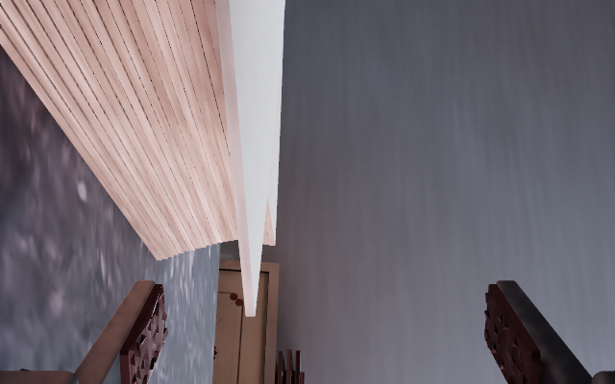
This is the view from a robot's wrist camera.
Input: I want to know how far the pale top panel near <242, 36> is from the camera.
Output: 20.9 cm
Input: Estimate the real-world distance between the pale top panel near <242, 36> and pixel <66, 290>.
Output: 15.3 cm
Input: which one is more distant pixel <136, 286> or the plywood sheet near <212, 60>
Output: the plywood sheet near <212, 60>
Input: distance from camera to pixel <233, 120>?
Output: 20.6 cm
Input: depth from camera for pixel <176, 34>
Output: 25.1 cm
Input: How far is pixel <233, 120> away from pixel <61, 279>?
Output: 13.6 cm
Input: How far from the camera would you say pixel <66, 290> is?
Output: 30.7 cm
